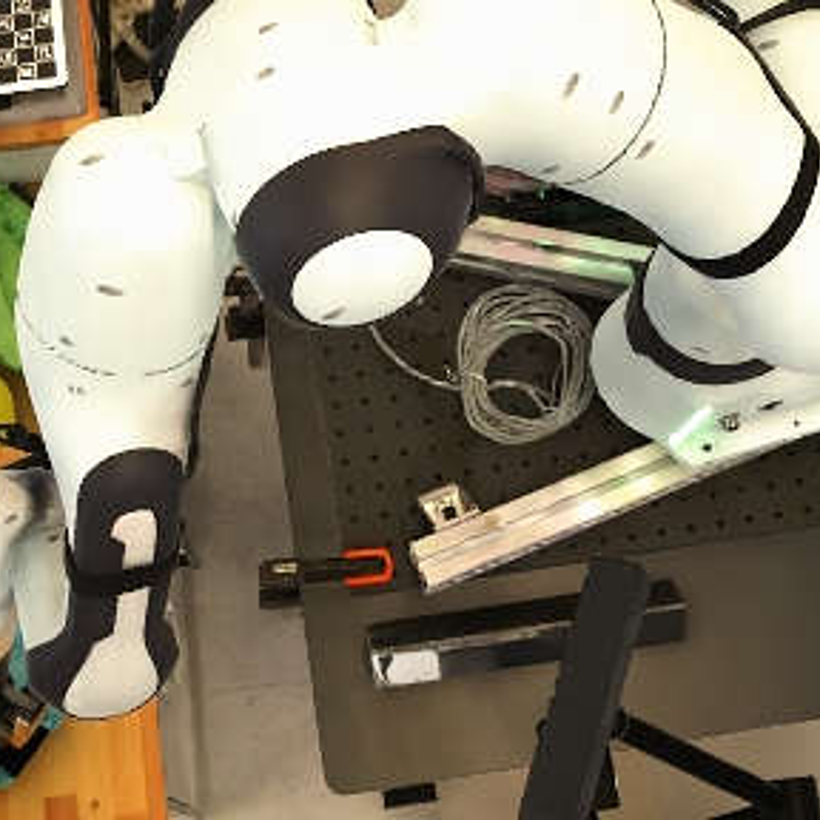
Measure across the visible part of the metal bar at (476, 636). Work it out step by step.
Real size: about 5.1 cm
Endpoints: (472, 609), (482, 671)
Apparent size = sqrt((482 - 472)^2 + (671 - 609)^2) = 63 px
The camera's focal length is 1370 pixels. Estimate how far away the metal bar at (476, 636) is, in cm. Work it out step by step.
Depth = focal length * real size / apparent size = 1370 * 5.1 / 63 = 110.9 cm
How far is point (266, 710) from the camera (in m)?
1.81
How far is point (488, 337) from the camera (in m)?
1.18
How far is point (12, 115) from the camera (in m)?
1.42
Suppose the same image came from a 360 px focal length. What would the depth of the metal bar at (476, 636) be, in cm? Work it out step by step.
Depth = focal length * real size / apparent size = 360 * 5.1 / 63 = 29.1 cm
